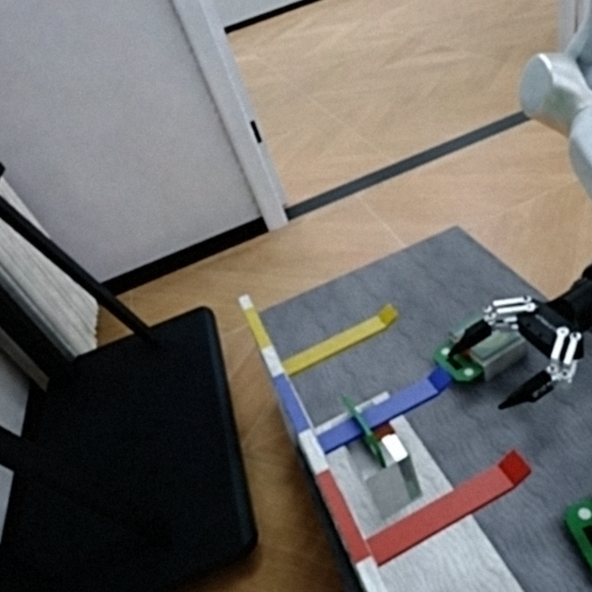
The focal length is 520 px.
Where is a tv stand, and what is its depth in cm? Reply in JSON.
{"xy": [175, 483], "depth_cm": 92.9}
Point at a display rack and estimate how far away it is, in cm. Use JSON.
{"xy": [442, 589], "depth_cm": 51.5}
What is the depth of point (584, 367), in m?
0.68
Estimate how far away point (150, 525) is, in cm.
81.4
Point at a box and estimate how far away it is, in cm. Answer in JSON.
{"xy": [394, 480], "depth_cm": 47.6}
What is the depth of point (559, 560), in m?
0.52
